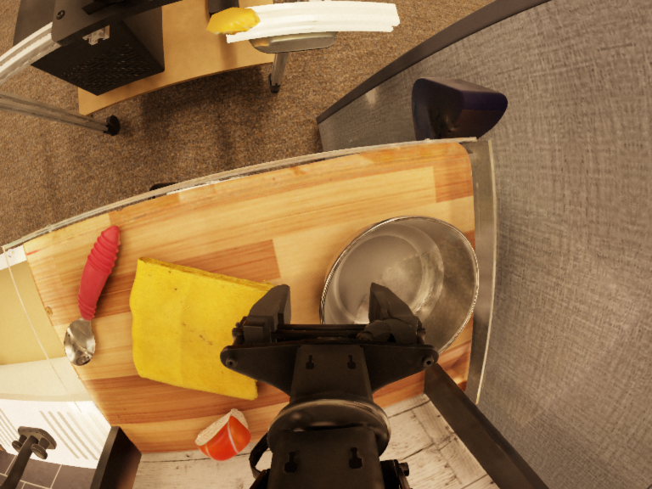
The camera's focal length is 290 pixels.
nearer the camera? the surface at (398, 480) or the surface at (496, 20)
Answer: The surface at (398, 480).
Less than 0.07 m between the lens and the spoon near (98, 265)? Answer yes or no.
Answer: No.
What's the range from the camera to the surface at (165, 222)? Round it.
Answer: Roughly 0.18 m.
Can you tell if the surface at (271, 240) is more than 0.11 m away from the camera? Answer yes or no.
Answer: Yes.
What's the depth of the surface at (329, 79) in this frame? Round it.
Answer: Roughly 0.67 m.
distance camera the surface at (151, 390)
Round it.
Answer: Roughly 0.20 m.
